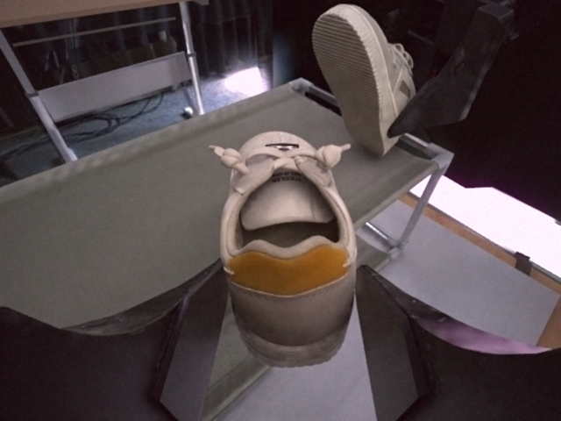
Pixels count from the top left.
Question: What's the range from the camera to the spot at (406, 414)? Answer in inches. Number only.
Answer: 3.5

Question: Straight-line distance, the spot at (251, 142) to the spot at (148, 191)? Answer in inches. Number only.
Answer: 6.3

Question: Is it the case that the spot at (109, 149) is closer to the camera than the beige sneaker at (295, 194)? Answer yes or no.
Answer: no

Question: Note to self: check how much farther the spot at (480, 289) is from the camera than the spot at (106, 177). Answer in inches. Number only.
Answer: 4.9

